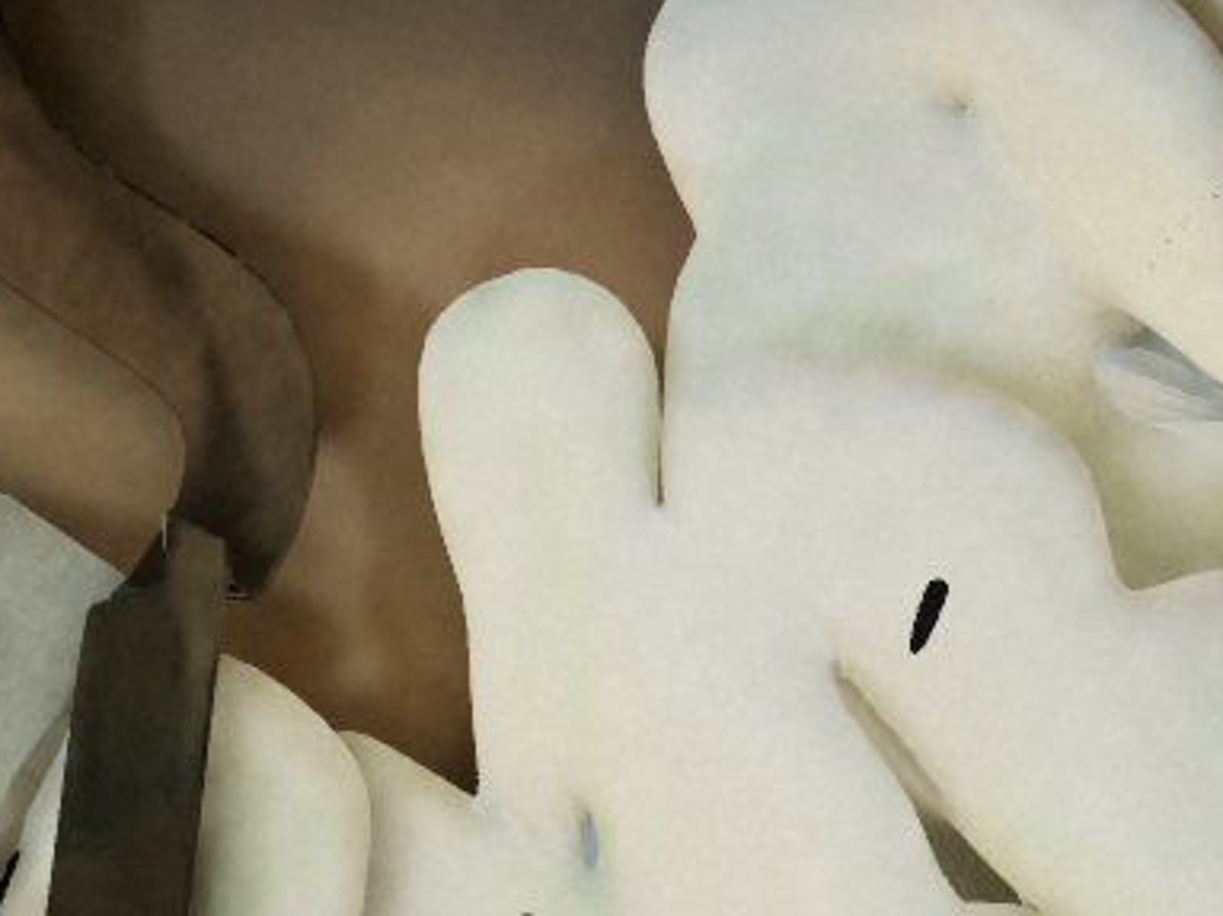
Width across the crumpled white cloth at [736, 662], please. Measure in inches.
4.5 inches or so.
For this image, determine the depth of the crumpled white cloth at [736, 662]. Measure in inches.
Approximately 28.3 inches.
